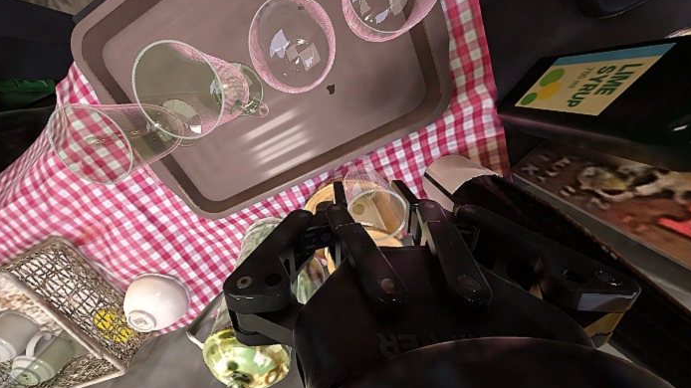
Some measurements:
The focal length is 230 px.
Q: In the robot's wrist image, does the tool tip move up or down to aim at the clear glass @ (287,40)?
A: up
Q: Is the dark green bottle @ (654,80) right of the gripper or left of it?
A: right
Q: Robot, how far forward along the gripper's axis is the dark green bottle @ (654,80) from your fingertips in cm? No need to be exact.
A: 4
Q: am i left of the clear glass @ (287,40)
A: no
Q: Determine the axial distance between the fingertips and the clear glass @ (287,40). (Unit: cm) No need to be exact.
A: 16
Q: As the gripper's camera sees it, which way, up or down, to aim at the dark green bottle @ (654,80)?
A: up
